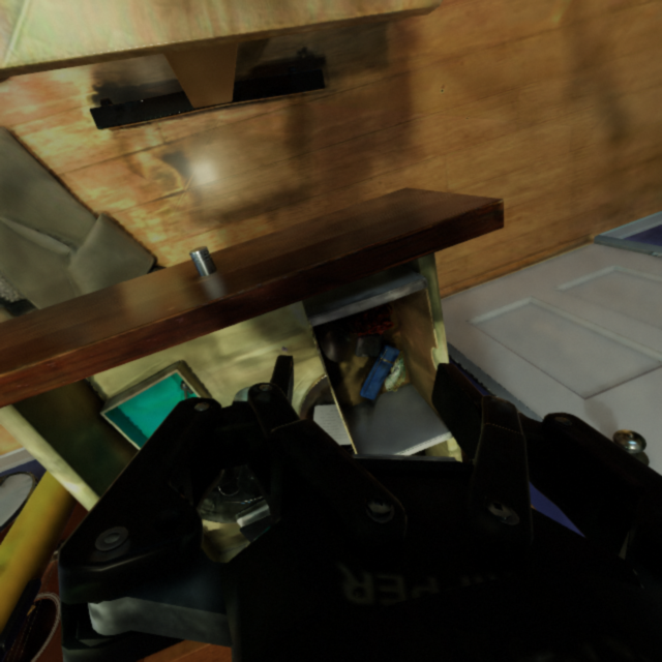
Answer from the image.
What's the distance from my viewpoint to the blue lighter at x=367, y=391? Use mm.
Approx. 333 mm
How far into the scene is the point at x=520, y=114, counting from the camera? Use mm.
Approx. 1266 mm
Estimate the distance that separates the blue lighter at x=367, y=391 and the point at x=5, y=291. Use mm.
Approx. 1301 mm
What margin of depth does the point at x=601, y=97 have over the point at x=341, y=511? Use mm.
Approx. 1247 mm
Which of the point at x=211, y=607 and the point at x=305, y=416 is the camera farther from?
The point at x=305, y=416
